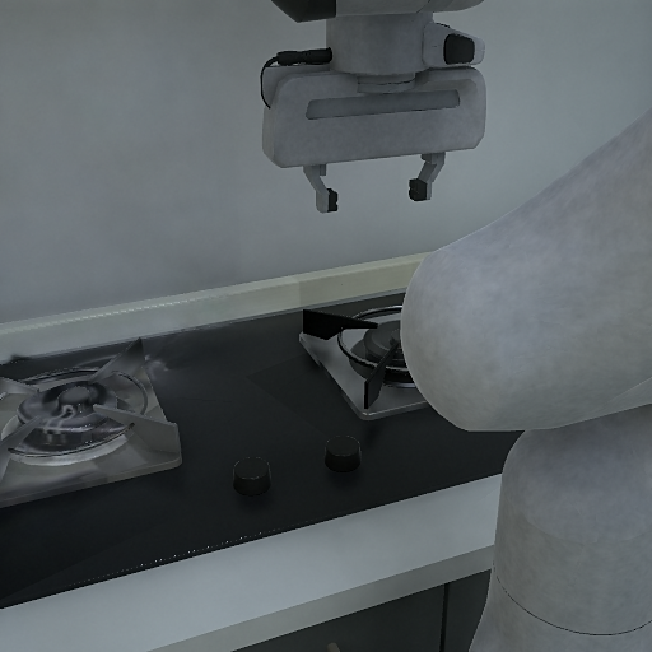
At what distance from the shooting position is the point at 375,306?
119.5cm

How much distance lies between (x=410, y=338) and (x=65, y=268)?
31.01 inches

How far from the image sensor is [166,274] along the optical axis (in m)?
1.14

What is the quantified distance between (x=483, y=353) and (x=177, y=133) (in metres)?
0.79

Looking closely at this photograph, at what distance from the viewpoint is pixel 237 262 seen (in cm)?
117.5

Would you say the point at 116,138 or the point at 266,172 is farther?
the point at 266,172

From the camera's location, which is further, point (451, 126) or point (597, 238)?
point (451, 126)

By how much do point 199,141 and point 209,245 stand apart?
0.15 m

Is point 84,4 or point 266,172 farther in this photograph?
point 266,172

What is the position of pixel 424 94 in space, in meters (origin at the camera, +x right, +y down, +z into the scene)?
(0.085, -0.199, 0.697)

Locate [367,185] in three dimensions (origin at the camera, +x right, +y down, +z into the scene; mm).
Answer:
(61, -208, 1200)

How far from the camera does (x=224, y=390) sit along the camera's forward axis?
3.252 ft

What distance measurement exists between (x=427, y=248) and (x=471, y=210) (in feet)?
0.31

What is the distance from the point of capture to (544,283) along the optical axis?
36.1cm

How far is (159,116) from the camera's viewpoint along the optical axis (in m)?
1.04

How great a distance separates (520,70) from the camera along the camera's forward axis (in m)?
1.21

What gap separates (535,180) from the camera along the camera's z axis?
1.31 metres
